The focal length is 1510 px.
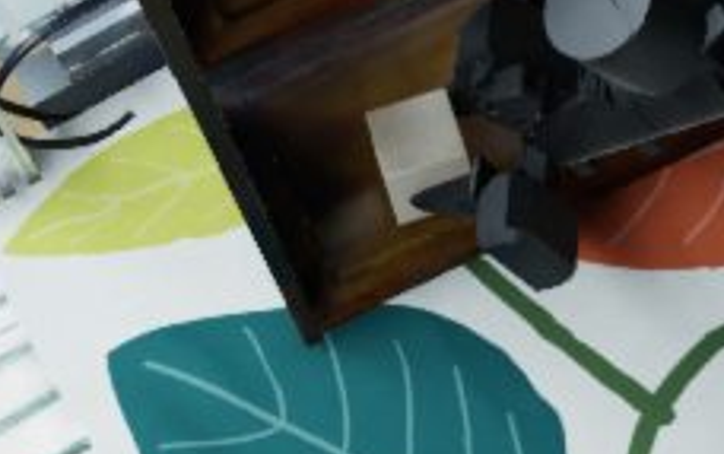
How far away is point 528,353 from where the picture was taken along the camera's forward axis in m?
0.868

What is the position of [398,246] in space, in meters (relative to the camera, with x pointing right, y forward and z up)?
(0.022, 0.902, -0.011)

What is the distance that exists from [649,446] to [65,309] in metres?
0.366

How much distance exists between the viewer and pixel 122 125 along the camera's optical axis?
1.004m

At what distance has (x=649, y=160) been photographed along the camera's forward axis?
2.955 ft

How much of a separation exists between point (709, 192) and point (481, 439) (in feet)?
0.678

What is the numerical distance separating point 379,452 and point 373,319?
3.34 inches

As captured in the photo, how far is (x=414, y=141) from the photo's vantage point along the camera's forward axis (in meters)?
0.856

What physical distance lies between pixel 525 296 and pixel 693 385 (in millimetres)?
111

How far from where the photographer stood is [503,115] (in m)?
0.761

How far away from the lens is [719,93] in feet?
2.449

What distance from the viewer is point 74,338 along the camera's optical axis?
92.7 cm

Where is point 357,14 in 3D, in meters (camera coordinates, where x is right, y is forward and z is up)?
(-0.002, 0.676, 0.096)

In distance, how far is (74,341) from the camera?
36.45 inches

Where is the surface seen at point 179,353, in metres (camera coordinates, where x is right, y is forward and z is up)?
(-0.109, 0.905, -0.076)

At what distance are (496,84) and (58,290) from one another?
0.340 metres

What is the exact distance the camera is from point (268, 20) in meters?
0.674
